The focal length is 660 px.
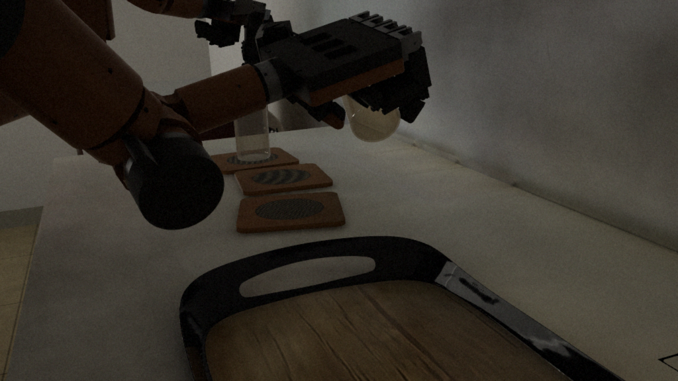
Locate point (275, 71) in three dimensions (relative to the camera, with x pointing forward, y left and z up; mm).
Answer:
(697, 67, 125)

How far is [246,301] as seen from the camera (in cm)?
66.3

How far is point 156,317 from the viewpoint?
26.01 inches

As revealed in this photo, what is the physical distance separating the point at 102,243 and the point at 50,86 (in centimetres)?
41.6

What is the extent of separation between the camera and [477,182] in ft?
3.53

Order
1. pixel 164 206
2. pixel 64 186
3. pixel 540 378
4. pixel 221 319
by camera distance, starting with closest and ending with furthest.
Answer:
pixel 540 378 < pixel 164 206 < pixel 221 319 < pixel 64 186

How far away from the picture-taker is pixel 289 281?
730 millimetres

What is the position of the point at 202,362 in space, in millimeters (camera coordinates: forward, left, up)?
(561, 116, -146)

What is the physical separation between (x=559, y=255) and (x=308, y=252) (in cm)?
29.4

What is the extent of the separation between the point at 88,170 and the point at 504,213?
2.662 feet

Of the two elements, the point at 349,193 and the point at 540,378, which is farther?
the point at 349,193

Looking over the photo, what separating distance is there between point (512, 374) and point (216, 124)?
0.38 m

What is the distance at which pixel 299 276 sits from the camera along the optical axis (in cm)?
74.2

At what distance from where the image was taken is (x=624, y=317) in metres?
0.61

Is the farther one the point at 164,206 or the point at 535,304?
the point at 535,304

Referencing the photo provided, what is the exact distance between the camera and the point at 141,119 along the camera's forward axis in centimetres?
56.5

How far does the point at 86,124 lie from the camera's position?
53.4 centimetres
